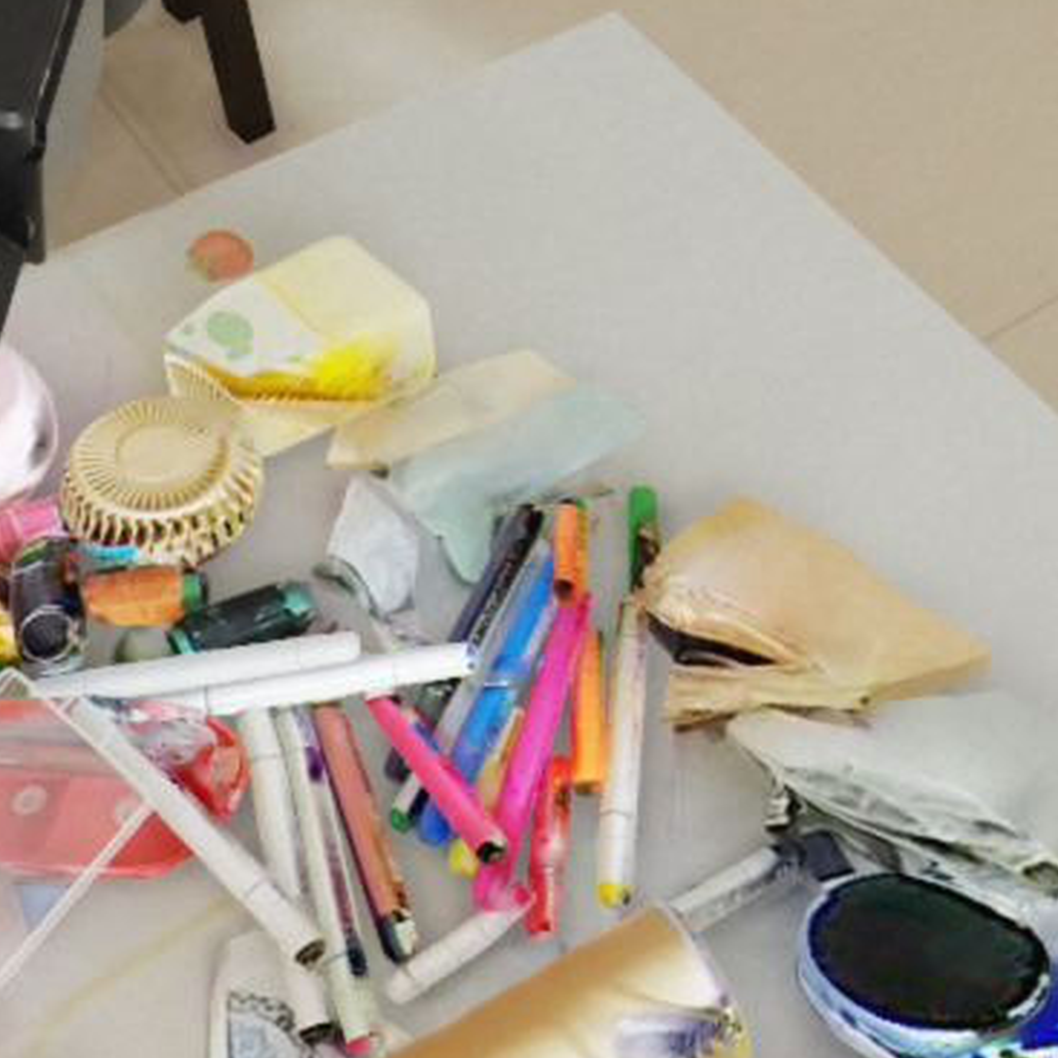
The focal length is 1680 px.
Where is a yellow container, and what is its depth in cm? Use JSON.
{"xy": [332, 327], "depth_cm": 74.6}
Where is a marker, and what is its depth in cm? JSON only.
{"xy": [292, 727], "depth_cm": 67.7}
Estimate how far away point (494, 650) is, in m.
0.705
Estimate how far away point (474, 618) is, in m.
0.713
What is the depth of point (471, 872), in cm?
65.1
